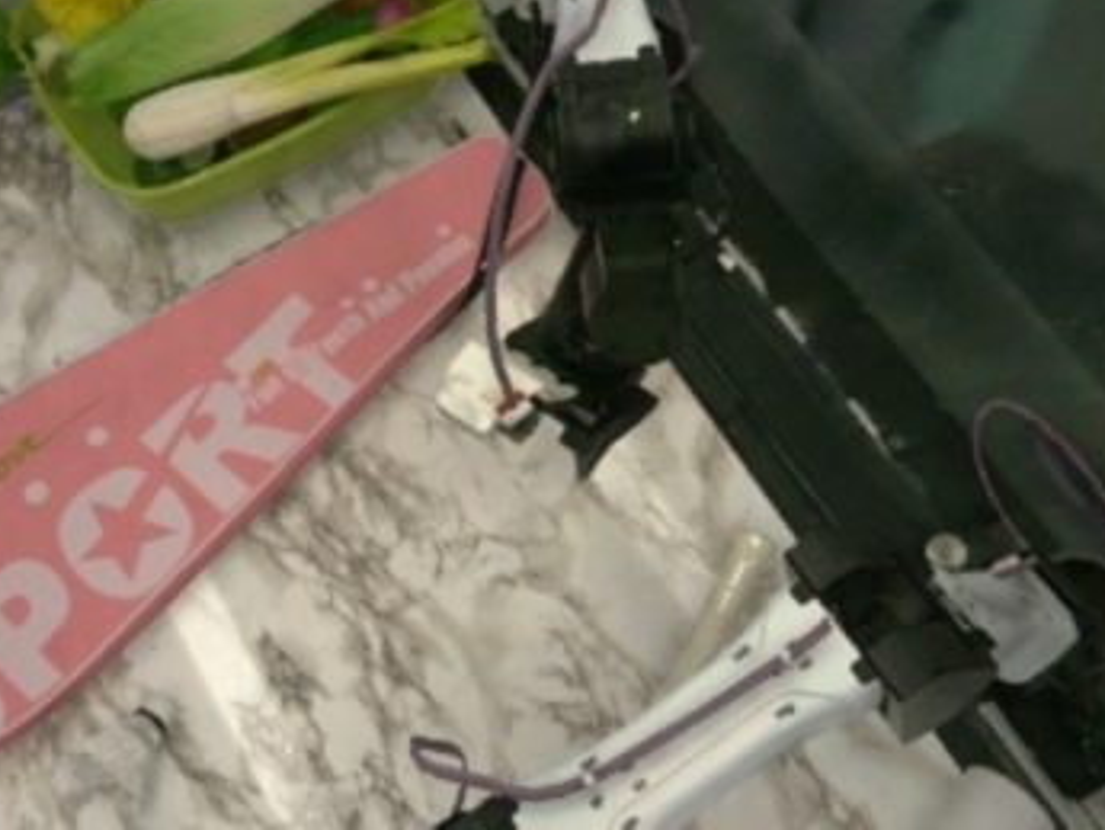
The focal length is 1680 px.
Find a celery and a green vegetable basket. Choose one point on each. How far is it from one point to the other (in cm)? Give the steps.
Celery: at (309, 81), depth ≈ 135.4 cm
Green vegetable basket: at (312, 136), depth ≈ 139.6 cm
Difference across the image ≈ 4.0 cm
Depth difference = 139.6 - 135.4 = 4.2 cm
Distance = √(difference across the image² + depth difference²) = √(4.0² + 4.2²) = 5.8 cm
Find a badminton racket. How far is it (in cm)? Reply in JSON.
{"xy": [754, 552], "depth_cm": 122.1}
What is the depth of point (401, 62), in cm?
136.8
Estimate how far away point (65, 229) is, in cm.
143.0
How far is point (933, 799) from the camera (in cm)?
115.6
